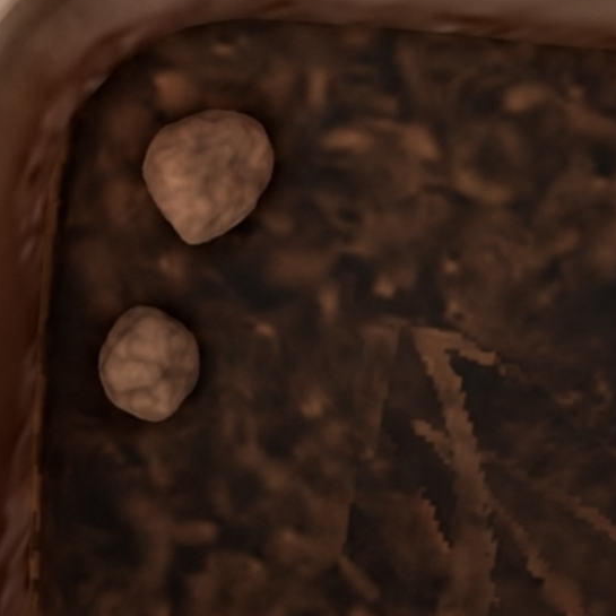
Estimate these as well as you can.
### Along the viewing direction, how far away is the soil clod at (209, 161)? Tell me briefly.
It's 23.9 cm away.

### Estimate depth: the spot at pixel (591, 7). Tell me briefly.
It's roughly 23.0 cm from the lens.

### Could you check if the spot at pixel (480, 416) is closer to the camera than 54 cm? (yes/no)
yes

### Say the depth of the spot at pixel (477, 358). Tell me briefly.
Estimated at 26.4 cm.

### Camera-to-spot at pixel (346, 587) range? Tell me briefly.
Roughly 27.2 cm from the viewpoint.

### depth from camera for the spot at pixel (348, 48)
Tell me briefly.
The spot at pixel (348, 48) sits about 25.1 cm away.

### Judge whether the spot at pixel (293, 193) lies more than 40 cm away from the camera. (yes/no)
no

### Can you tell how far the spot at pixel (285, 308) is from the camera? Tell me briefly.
About 26.1 cm.

